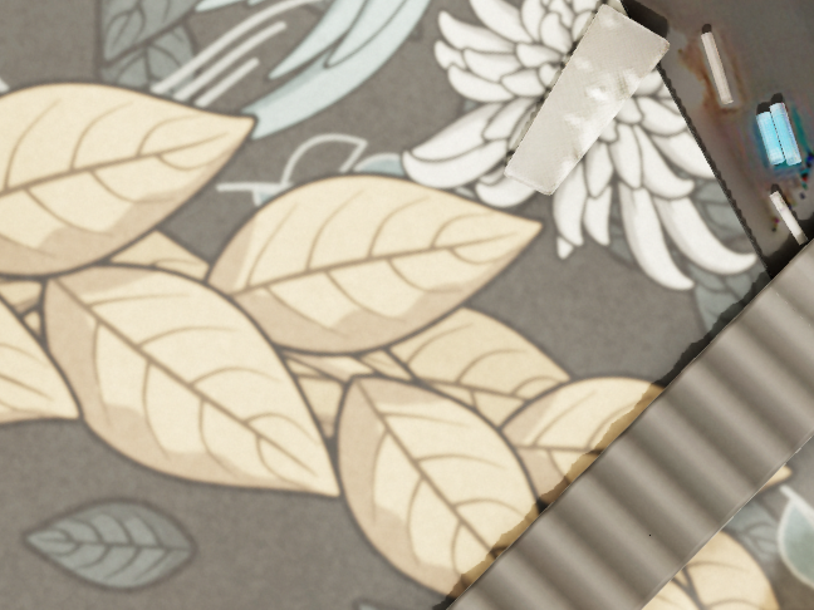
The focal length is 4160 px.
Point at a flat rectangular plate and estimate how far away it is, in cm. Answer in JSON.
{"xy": [606, 89], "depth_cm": 65.4}
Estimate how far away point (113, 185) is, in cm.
64.8
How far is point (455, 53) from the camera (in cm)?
65.7
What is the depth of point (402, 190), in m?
0.65
